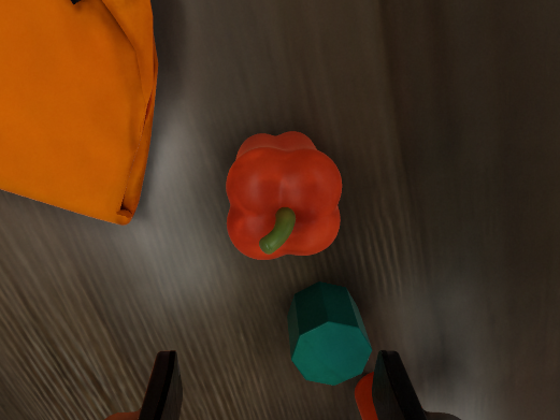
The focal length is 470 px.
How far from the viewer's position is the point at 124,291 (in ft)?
0.826

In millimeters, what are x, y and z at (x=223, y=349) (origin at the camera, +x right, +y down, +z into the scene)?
(-34, 84, 268)

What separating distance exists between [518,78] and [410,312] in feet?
0.410

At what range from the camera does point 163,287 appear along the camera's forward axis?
0.252m

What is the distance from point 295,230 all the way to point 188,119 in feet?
0.259

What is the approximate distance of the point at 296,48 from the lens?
21.5 centimetres

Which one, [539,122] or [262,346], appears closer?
[539,122]

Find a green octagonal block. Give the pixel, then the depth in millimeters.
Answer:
[340,351], 223 millimeters

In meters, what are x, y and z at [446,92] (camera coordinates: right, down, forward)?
(0.073, -0.050, 0.224)

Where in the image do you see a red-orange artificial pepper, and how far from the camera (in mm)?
(272, 225), 181 mm

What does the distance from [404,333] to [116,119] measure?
19.1 centimetres

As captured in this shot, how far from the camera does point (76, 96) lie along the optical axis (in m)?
0.198

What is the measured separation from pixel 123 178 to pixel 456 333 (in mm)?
202

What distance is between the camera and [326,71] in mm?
219

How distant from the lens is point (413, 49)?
217 mm

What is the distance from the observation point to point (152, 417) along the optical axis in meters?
0.122

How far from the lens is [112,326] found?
0.259 metres

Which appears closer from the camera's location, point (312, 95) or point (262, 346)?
point (312, 95)
